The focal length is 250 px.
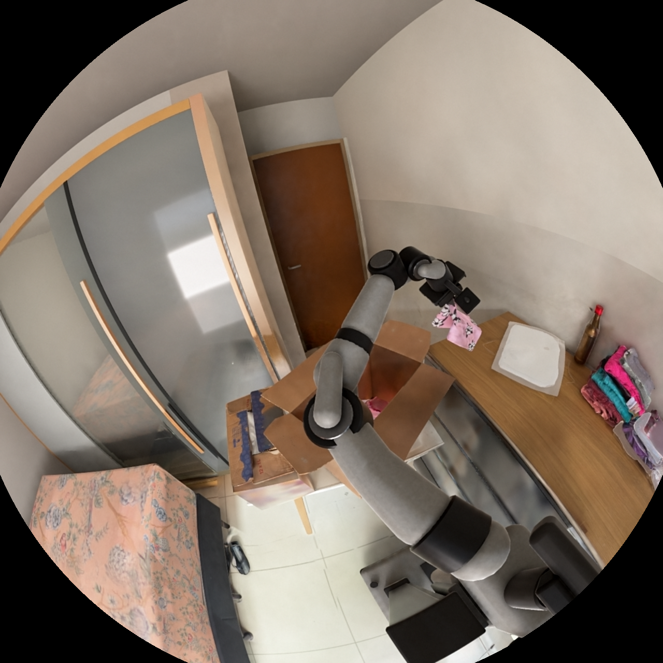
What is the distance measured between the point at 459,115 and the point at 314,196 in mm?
1555

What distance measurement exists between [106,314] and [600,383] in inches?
72.96

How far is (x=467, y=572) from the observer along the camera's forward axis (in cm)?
14.4

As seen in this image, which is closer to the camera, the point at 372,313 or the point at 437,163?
the point at 372,313

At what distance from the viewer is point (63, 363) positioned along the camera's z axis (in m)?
0.810

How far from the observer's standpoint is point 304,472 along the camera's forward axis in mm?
518

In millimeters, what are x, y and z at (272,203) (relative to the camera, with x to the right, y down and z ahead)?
(-528, -1141, 1973)

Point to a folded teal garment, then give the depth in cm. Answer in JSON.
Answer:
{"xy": [596, 376], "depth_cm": 42.9}

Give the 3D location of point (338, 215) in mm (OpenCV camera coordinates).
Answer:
(67, -1109, 2197)

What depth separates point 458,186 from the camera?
0.947m

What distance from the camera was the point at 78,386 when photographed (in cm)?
90.0

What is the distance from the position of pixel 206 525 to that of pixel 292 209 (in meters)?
2.509

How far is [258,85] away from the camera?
3.557 ft

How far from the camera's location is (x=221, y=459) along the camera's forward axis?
1436mm

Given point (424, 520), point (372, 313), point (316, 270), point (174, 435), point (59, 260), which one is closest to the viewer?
point (424, 520)

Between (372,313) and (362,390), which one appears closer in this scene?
(372,313)

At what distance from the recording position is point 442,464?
0.947 meters

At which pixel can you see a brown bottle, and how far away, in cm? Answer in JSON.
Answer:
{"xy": [592, 326], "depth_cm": 49.3}

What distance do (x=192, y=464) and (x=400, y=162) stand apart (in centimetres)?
251.6
